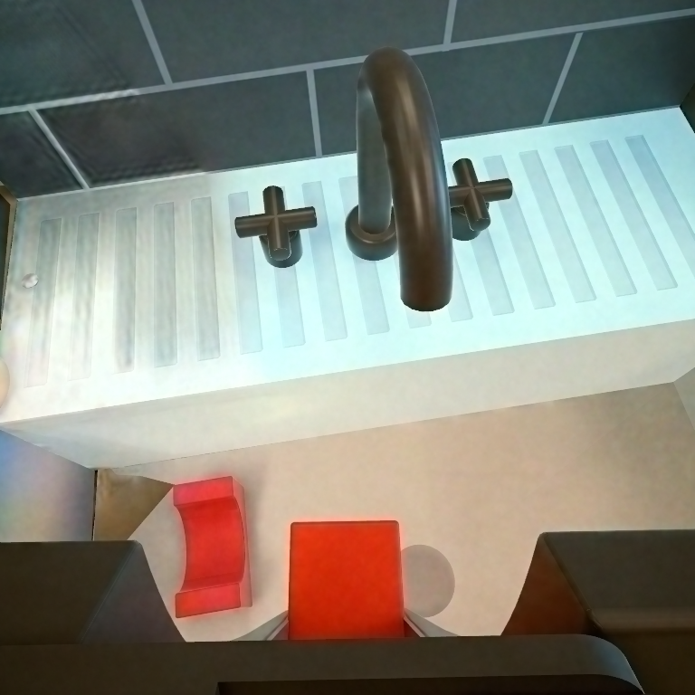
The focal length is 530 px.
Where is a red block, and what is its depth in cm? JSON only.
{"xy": [225, 528], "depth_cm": 27.2}
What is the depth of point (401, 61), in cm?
13.4
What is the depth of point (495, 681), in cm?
3.5
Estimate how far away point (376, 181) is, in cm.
20.2
